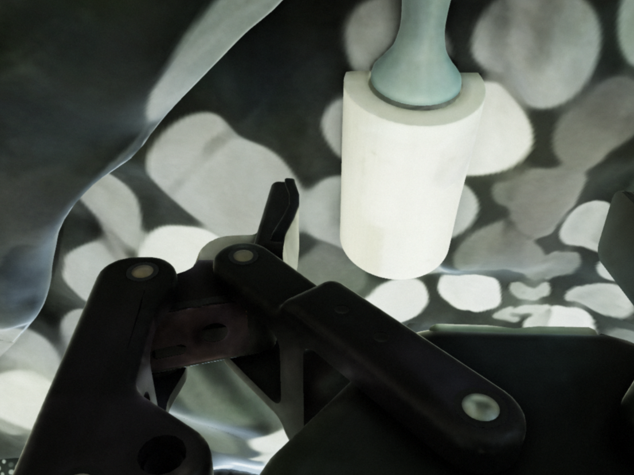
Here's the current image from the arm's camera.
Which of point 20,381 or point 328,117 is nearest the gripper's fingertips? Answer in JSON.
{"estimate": "point 328,117"}
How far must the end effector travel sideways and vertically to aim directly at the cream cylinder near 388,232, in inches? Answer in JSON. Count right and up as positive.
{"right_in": -0.3, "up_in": -2.3}
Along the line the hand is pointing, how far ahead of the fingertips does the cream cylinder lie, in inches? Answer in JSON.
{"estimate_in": 3.4}
